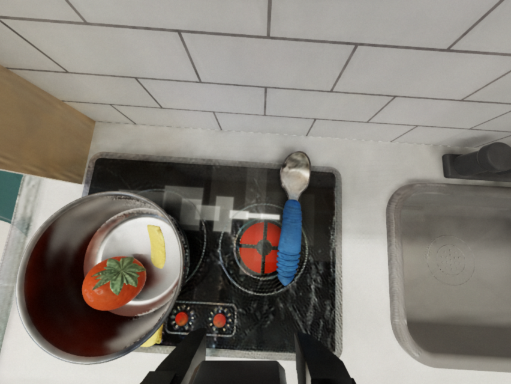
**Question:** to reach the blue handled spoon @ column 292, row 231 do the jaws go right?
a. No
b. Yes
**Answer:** b. Yes

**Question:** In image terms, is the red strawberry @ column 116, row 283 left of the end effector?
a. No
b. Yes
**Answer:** b. Yes

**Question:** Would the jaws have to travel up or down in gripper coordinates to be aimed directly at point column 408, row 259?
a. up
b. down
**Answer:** a. up

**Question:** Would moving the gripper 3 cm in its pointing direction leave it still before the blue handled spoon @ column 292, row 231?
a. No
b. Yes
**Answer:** b. Yes

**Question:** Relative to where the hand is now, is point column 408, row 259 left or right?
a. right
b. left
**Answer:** a. right

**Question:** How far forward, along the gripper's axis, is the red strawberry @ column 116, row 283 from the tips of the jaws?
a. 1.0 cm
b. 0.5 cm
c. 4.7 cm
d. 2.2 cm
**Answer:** d. 2.2 cm

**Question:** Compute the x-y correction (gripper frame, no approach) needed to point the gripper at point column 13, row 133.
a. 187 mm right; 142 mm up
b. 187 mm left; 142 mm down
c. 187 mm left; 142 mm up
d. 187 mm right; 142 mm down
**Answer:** c. 187 mm left; 142 mm up

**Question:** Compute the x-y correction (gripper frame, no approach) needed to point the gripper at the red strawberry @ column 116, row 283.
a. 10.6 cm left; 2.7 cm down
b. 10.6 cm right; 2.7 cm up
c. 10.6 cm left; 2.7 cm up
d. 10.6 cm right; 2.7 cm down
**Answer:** c. 10.6 cm left; 2.7 cm up

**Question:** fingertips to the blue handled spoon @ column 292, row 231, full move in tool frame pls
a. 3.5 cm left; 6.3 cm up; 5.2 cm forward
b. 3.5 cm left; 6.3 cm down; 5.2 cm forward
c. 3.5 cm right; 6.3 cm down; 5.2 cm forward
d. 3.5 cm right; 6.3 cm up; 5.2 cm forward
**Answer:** d. 3.5 cm right; 6.3 cm up; 5.2 cm forward

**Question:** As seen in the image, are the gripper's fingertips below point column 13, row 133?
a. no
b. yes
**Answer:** b. yes

